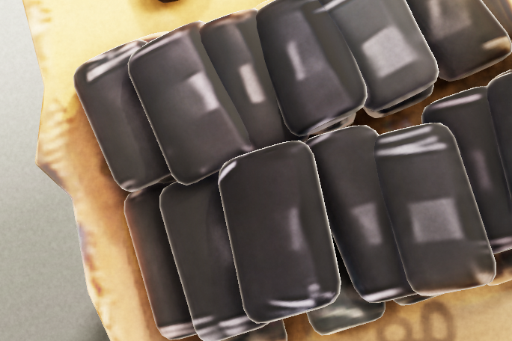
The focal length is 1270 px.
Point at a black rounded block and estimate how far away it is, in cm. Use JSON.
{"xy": [304, 77], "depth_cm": 59.5}
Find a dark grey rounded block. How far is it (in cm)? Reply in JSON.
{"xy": [177, 56], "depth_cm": 61.2}
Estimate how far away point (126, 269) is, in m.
0.642
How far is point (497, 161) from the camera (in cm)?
58.4
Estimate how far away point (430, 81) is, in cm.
59.6
